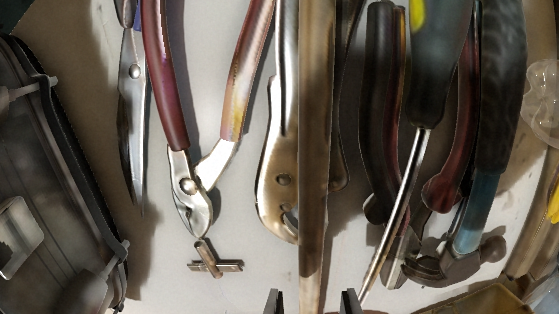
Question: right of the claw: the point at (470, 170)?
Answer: yes

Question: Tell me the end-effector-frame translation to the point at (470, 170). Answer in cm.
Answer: 9.6 cm right / 7.4 cm up / 1.7 cm forward

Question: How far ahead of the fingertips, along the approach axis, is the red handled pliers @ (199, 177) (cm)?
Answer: 2.3 cm

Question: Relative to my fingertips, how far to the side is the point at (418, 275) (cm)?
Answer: 7.5 cm right

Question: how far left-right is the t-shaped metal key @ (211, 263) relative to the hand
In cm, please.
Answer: 7.5 cm left

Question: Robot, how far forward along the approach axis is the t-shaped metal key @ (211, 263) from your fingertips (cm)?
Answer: 4.1 cm

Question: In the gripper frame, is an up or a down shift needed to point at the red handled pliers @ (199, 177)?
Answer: up

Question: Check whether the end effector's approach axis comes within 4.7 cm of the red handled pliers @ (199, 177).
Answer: no

